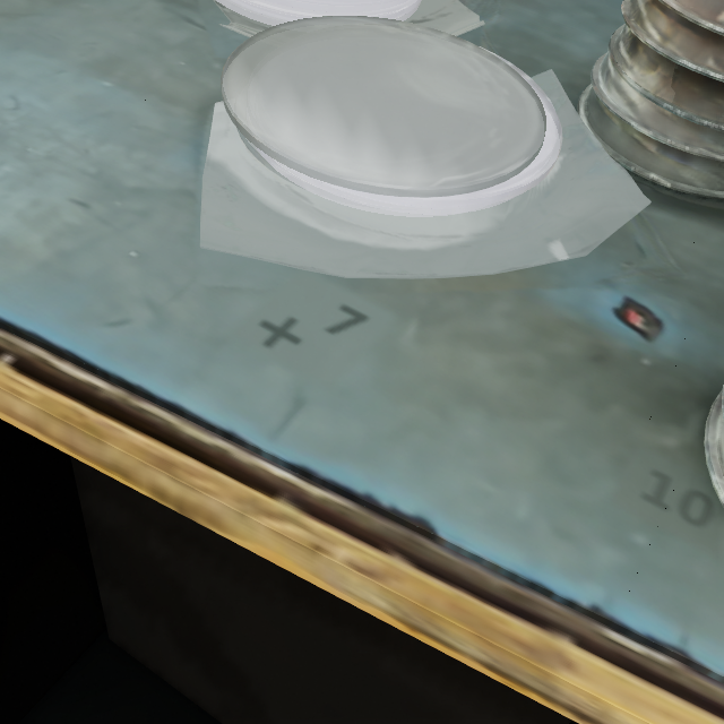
Does the translucent plastic lid at (455, 134) or the spot at pixel (65, 482) sit farther from the camera?
Answer: The spot at pixel (65, 482).
Give me the range from the camera to the spot at pixel (683, 122).
Answer: 24.4 cm.
Which one's further back, the spot at pixel (76, 498) or the spot at pixel (621, 154)?
Answer: The spot at pixel (76, 498).
If I'm looking through this camera, how far away is the spot at pixel (665, 122)?
Answer: 24.7 cm.
How far off is the spot at pixel (718, 117) from whoever took this picture?
Answer: 23.8 cm.
What depth would a depth sensor at the camera report for the spot at pixel (300, 606)?
Answer: 61.0 cm.
